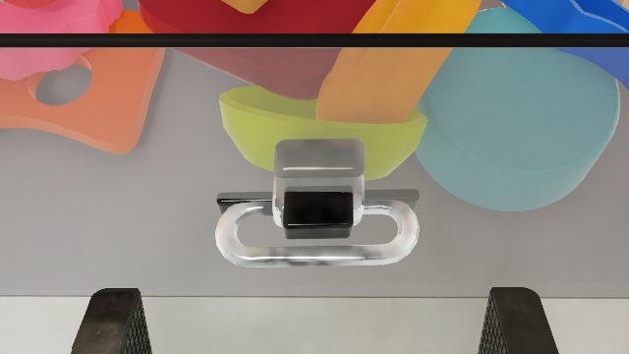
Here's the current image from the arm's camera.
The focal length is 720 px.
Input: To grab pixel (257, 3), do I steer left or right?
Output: left
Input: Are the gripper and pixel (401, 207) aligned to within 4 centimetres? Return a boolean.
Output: true
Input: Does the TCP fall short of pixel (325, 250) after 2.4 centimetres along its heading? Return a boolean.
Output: false
